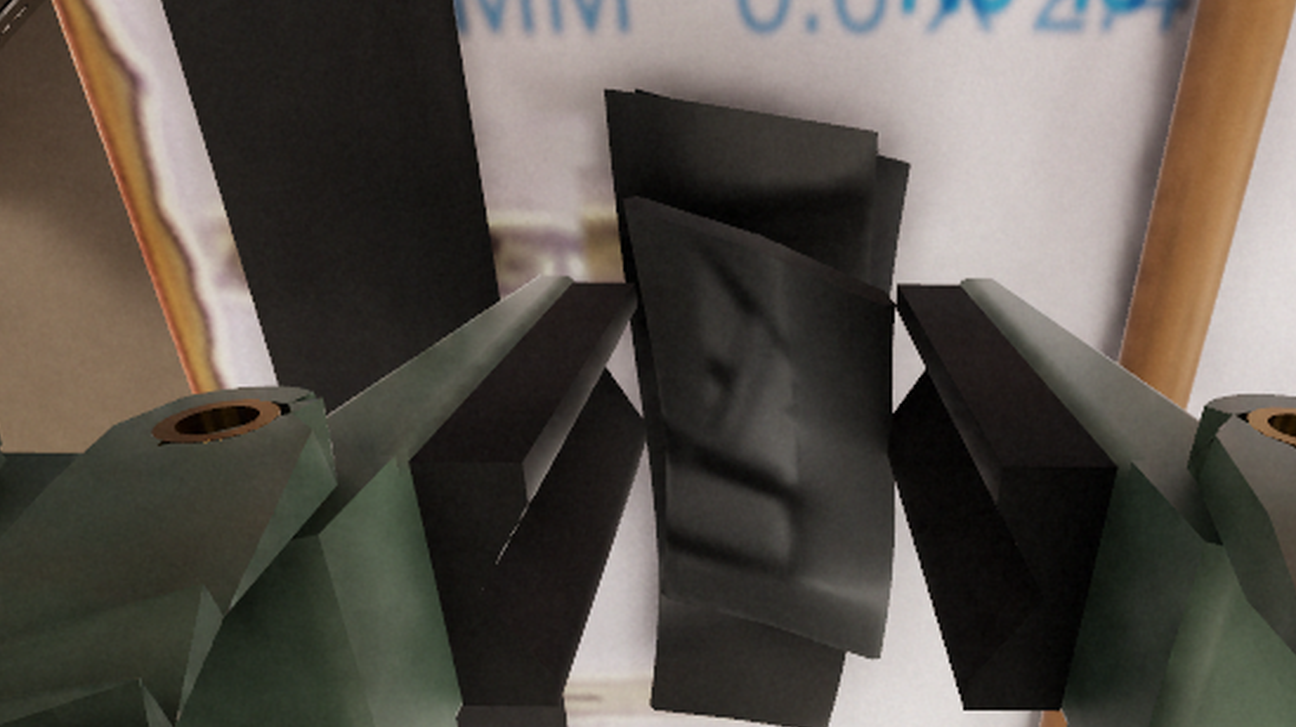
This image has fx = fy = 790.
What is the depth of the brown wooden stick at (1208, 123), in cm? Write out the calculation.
True size ≈ 1.1 cm
Opposite edges: (1173, 114), (1260, 137)
Size in pixels = sqrt((1260 - 1173)^2 + (137 - 114)^2) = 90 px
Distance = focal length * true size / size in pixels = 790 * 1.1 / 90 = 9.7 cm
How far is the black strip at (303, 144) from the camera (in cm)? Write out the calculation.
True size ≈ 3.7 cm
Opposite edges: (215, 172), (467, 95)
Size in pixels = sqrt((467 - 215)^2 + (172 - 95)^2) = 264 px
Distance = focal length * true size / size in pixels = 790 * 3.7 / 264 = 11.1 cm
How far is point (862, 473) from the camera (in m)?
0.107
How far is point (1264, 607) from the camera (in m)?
0.034
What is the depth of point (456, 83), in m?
0.105
